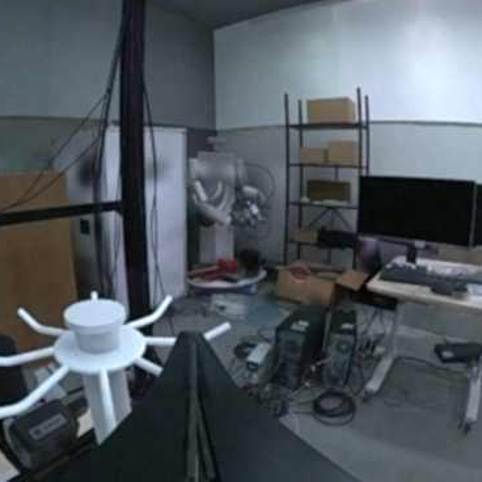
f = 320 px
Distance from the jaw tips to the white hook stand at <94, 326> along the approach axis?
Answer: 17 millimeters
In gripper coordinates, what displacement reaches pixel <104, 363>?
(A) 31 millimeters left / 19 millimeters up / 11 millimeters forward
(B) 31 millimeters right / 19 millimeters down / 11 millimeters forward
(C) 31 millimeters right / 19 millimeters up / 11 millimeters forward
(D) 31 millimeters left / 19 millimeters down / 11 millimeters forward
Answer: D
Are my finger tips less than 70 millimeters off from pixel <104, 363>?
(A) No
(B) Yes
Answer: B
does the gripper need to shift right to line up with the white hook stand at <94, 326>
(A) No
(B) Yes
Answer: A
